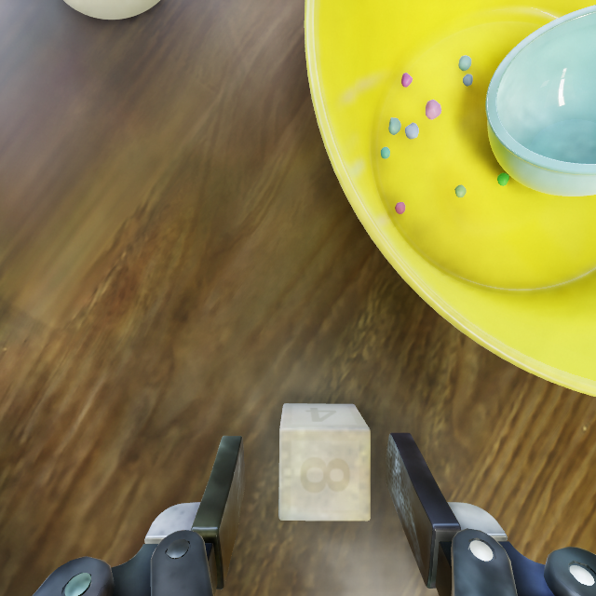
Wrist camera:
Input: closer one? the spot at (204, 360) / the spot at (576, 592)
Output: spot at (576, 592)
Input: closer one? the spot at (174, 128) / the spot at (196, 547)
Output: spot at (196, 547)
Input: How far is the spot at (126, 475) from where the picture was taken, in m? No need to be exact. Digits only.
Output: 0.14
